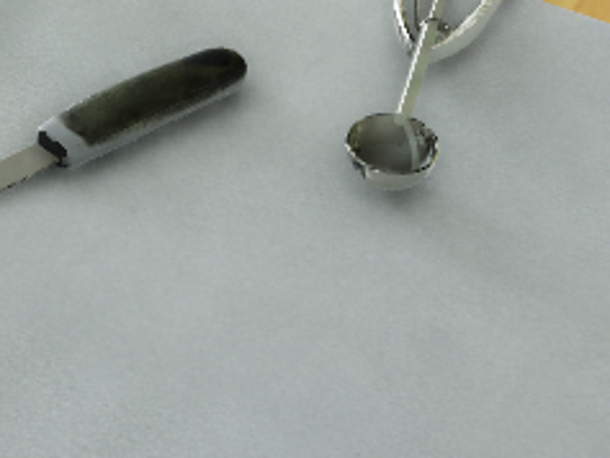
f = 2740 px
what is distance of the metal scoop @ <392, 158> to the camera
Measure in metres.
It's roughly 1.26 m from the lens.
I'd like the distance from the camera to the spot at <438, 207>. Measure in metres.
It's 1.25 m away.
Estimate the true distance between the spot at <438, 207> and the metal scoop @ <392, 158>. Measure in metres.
Looks like 0.03 m.
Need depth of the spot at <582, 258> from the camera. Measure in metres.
Close to 1.23 m.
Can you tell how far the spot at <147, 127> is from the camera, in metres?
Roughly 1.26 m.
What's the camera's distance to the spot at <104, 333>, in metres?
The camera is 1.16 m from the spot at <104, 333>.
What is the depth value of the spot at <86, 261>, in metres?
Close to 1.20 m.
